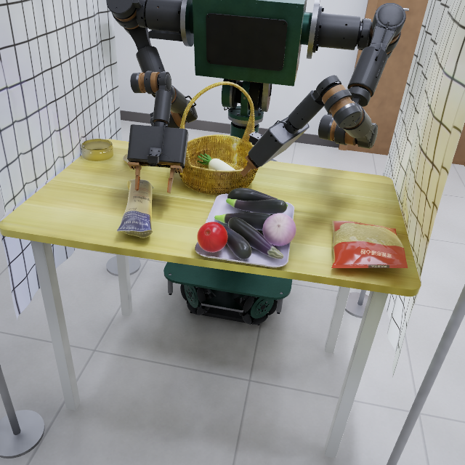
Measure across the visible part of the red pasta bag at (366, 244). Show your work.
True span ≈ 16.2 cm
Edges: (332, 244), (402, 244)
Span in pixels = 402 − 332 = 70 px
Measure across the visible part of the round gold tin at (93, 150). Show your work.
True span ≈ 9.6 cm
Edges: (81, 150), (113, 150)
Span in pixels = 113 − 81 = 32 px
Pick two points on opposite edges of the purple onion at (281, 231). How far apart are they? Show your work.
True span ≈ 7.8 cm
Edges: (268, 217), (291, 241)
Span in pixels = √((291 − 268)² + (241 − 217)²) = 33 px
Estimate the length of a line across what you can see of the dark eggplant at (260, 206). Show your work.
True span ≈ 14.5 cm
Edges: (231, 206), (286, 206)
Span in pixels = 286 − 231 = 55 px
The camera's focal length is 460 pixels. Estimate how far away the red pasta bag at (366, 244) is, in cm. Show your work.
Depth = focal length × true span ÷ span in pixels = 460 × 16.2 ÷ 70 = 106.5 cm
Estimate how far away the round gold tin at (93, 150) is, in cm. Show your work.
Depth = focal length × true span ÷ span in pixels = 460 × 9.6 ÷ 32 = 138.0 cm
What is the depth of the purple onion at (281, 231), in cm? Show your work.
Depth = focal length × true span ÷ span in pixels = 460 × 7.8 ÷ 33 = 108.7 cm
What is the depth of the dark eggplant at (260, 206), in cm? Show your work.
Depth = focal length × true span ÷ span in pixels = 460 × 14.5 ÷ 55 = 121.3 cm
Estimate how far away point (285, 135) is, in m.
1.014
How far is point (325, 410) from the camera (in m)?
1.591
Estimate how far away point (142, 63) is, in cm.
148.9
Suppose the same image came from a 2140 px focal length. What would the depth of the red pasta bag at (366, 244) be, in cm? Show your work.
Depth = focal length × true span ÷ span in pixels = 2140 × 16.2 ÷ 70 = 495.3 cm
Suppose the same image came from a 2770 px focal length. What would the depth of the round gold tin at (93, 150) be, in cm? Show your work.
Depth = focal length × true span ÷ span in pixels = 2770 × 9.6 ÷ 32 = 831.0 cm
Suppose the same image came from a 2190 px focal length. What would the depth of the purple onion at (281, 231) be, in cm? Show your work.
Depth = focal length × true span ÷ span in pixels = 2190 × 7.8 ÷ 33 = 517.6 cm
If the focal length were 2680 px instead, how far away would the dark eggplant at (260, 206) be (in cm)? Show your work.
Depth = focal length × true span ÷ span in pixels = 2680 × 14.5 ÷ 55 = 706.5 cm
